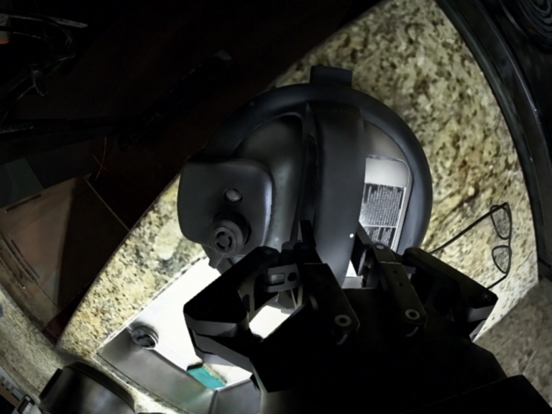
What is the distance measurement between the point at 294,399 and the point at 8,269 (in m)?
0.972

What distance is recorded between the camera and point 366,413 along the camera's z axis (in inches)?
1.21

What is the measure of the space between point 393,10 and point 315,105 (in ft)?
0.582

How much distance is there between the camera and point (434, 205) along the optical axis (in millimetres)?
267

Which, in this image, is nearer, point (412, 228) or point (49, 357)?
point (412, 228)

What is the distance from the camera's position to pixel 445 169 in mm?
252

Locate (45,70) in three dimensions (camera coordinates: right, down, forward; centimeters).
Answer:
(-11.0, -6.5, 7.0)

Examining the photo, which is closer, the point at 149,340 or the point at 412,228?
the point at 412,228

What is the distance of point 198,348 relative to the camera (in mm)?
83

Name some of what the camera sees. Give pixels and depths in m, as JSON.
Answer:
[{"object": "sink strainer", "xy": [151, 337], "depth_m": 0.542}, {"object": "cabinet door", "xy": [56, 253], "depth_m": 0.686}, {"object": "green sponge", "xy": [215, 382], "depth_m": 0.597}, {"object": "eyeglasses", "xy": [504, 252], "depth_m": 0.263}]

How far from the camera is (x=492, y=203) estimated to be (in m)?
0.262

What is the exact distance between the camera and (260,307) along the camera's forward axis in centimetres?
11.5

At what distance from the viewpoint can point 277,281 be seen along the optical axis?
0.402 ft

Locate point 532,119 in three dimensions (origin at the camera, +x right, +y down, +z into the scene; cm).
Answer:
(30.7, -10.5, 17.1)

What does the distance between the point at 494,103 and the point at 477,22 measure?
0.114 m

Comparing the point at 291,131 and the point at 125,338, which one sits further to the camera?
the point at 125,338

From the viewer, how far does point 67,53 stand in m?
0.076

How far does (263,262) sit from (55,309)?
923mm
